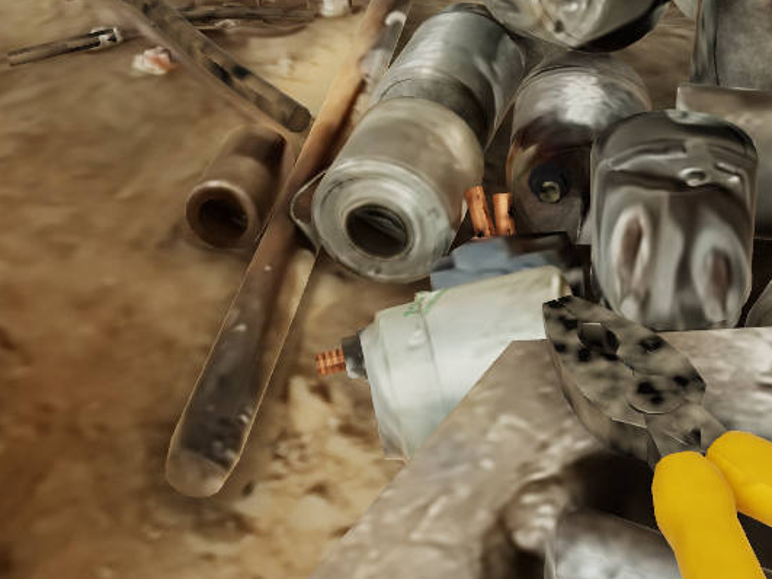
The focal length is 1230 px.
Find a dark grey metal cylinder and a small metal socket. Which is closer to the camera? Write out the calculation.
Dark grey metal cylinder: pixel (688, 184), depth: about 39.8 cm
Small metal socket: pixel (240, 202), depth: about 47.6 cm
Comparison: 39.8 < 47.6
Closer to the camera: dark grey metal cylinder
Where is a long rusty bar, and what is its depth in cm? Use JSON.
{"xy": [266, 285], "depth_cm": 43.8}
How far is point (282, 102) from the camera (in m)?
0.546
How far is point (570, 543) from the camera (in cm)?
25.4
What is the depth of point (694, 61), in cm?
54.1
